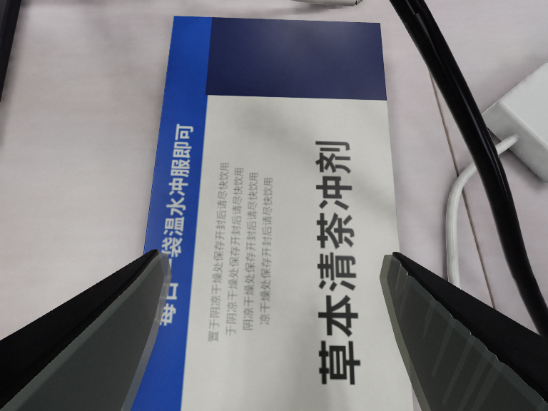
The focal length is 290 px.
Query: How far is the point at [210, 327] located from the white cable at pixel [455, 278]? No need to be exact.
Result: 0.10 m
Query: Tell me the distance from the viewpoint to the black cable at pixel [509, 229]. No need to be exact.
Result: 0.09 m
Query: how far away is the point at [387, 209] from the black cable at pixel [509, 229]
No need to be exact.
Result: 0.04 m
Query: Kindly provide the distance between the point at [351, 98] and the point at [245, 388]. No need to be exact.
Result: 0.12 m
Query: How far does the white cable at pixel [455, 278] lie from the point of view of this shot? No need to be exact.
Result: 0.12 m
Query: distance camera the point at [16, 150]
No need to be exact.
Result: 0.14 m
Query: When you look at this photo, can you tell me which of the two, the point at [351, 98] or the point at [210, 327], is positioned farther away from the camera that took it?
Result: The point at [351, 98]
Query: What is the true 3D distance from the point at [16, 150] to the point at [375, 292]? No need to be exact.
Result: 0.18 m
